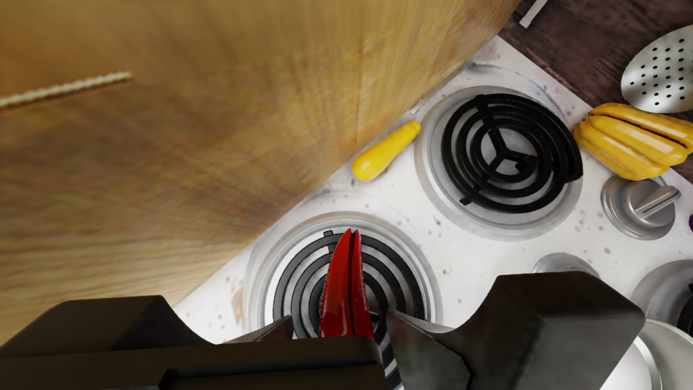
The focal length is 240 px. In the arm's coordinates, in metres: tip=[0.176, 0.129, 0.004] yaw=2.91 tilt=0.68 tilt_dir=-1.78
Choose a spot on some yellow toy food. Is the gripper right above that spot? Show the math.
Yellow toy food: at (382, 158)
Where the gripper would land: (340, 314)
Error right in the picture ≈ 0.036 m
Error up in the picture ≈ 0.107 m
Picture right, in the arm's axes = (cos(yaw), sin(yaw)) = (cos(2.91), sin(2.91)) = (-0.973, 0.230)
Picture up, in the arm's axes = (-sin(yaw), cos(yaw)) = (-0.230, -0.973)
Move = error right · picture right + error up · picture up = 0.036 · (-0.973, 0.230) + 0.107 · (-0.230, -0.973) = (-0.060, -0.096) m
New position = tip + move = (0.176, 0.129) + (-0.060, -0.096) = (0.116, 0.033) m
Distance to move = √((-0.060)² + (-0.096)²) = 0.113 m
Lined up (within 0.02 m)? 0.113 ≥ 0.02, so no
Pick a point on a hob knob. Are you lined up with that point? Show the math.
Hob knob: at (643, 208)
Where the gripper would land: (340, 314)
Error right in the picture ≈ 0.232 m
Error up in the picture ≈ 0.061 m
Picture right, in the arm's axes = (cos(yaw), sin(yaw)) = (cos(2.91), sin(2.91)) = (-0.973, 0.230)
Picture up, in the arm's axes = (-sin(yaw), cos(yaw)) = (-0.230, -0.973)
Move = error right · picture right + error up · picture up = 0.232 · (-0.973, 0.230) + 0.061 · (-0.230, -0.973) = (-0.240, -0.006) m
New position = tip + move = (0.176, 0.129) + (-0.240, -0.006) = (-0.064, 0.123) m
Distance to move = √((-0.240)² + (-0.006)²) = 0.240 m
Lined up (within 0.02 m)? 0.240 ≥ 0.02, so no
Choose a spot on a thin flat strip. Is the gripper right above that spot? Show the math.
Thin flat strip: at (426, 100)
Where the gripper would land: (340, 314)
Error right in the picture ≈ 0.084 m
Error up in the picture ≈ 0.168 m
Picture right, in the arm's axes = (cos(yaw), sin(yaw)) = (cos(2.91), sin(2.91)) = (-0.973, 0.230)
Picture up, in the arm's axes = (-sin(yaw), cos(yaw)) = (-0.230, -0.973)
Move = error right · picture right + error up · picture up = 0.084 · (-0.973, 0.230) + 0.168 · (-0.230, -0.973) = (-0.120, -0.144) m
New position = tip + move = (0.176, 0.129) + (-0.120, -0.144) = (0.056, -0.015) m
Distance to move = √((-0.120)² + (-0.144)²) = 0.187 m
Lined up (within 0.02 m)? 0.187 ≥ 0.02, so no
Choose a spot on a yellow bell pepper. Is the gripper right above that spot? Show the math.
Yellow bell pepper: at (654, 143)
Where the gripper would land: (340, 314)
Error right in the picture ≈ 0.222 m
Error up in the picture ≈ 0.101 m
Picture right, in the arm's axes = (cos(yaw), sin(yaw)) = (cos(2.91), sin(2.91)) = (-0.973, 0.230)
Picture up, in the arm's axes = (-sin(yaw), cos(yaw)) = (-0.230, -0.973)
Move = error right · picture right + error up · picture up = 0.222 · (-0.973, 0.230) + 0.101 · (-0.230, -0.973) = (-0.239, -0.047) m
New position = tip + move = (0.176, 0.129) + (-0.239, -0.047) = (-0.063, 0.082) m
Distance to move = √((-0.239)² + (-0.047)²) = 0.244 m
Lined up (within 0.02 m)? 0.244 ≥ 0.02, so no
